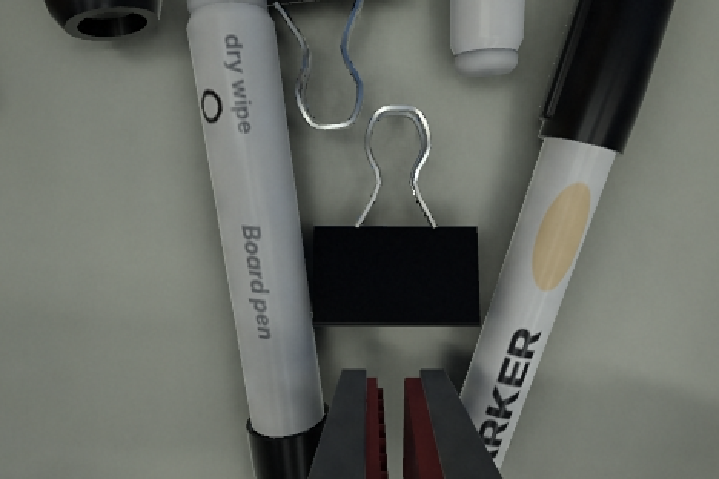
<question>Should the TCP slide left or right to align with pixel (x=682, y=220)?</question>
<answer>right</answer>
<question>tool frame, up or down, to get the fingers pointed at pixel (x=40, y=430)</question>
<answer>Down.</answer>
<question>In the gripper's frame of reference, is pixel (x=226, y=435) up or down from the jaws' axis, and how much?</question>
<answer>Down by 1.8 cm.</answer>
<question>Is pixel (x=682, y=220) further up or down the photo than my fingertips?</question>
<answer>Up.</answer>
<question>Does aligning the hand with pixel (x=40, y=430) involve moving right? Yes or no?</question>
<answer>No.</answer>
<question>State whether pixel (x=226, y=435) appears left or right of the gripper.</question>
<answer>left</answer>
